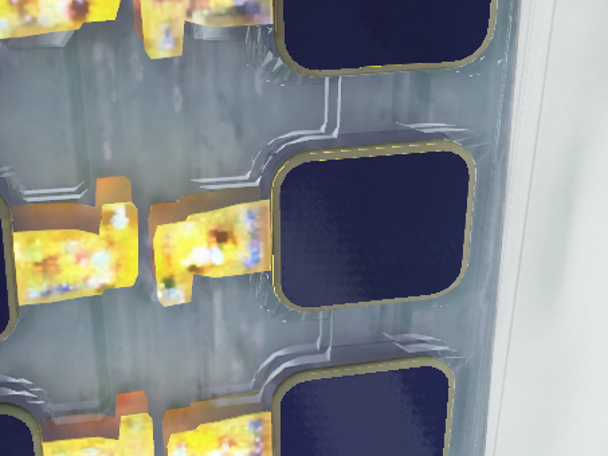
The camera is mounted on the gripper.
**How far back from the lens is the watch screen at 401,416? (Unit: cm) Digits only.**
22.3

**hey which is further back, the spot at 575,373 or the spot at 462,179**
spot at 575,373

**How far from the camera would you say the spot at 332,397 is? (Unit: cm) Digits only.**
21.6

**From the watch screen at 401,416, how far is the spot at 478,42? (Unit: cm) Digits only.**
8.4

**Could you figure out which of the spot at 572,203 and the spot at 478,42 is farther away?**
spot at 572,203

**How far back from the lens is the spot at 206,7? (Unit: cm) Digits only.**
17.3

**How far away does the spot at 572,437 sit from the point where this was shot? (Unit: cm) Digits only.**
25.2

